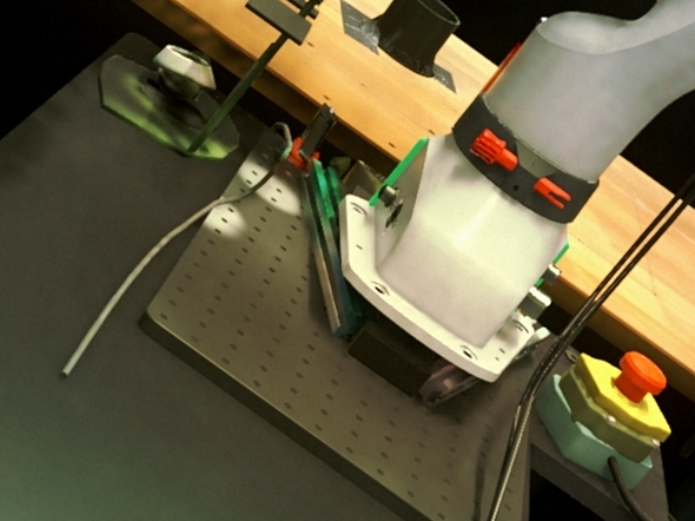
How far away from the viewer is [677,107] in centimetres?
254.4

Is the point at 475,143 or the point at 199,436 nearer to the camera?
the point at 199,436

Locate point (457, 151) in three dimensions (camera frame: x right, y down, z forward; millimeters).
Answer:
(84, -83, 1326)

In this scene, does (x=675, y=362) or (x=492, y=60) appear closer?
(x=675, y=362)

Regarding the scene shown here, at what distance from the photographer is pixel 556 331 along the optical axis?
8.746 ft

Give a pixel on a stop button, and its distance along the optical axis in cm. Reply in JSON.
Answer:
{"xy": [626, 426], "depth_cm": 141.2}

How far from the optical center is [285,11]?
4.586 feet

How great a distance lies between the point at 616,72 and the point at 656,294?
0.652m

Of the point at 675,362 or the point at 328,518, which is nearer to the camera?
the point at 328,518

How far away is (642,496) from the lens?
1.450 meters

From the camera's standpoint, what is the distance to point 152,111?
1438 mm

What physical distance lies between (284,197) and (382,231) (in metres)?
0.142

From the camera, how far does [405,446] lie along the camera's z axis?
121.5 cm

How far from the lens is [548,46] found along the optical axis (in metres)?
1.301

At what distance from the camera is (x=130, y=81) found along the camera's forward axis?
4.788 ft

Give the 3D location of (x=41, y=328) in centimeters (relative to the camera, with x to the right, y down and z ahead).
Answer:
(-18.8, 4.2, 105.7)

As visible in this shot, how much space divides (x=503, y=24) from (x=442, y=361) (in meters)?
1.301

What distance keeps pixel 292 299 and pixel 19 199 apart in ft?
0.751
